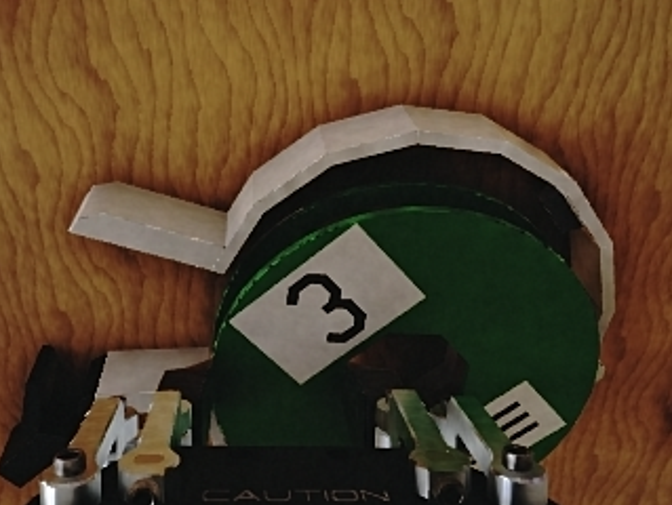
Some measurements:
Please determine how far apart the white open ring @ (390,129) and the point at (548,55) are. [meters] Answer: 0.058
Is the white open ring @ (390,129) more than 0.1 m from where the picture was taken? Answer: yes
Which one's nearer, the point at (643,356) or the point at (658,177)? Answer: point at (658,177)
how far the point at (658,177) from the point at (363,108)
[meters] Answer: 0.107
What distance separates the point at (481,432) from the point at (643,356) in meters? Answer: 0.172
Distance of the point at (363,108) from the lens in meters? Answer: 0.213
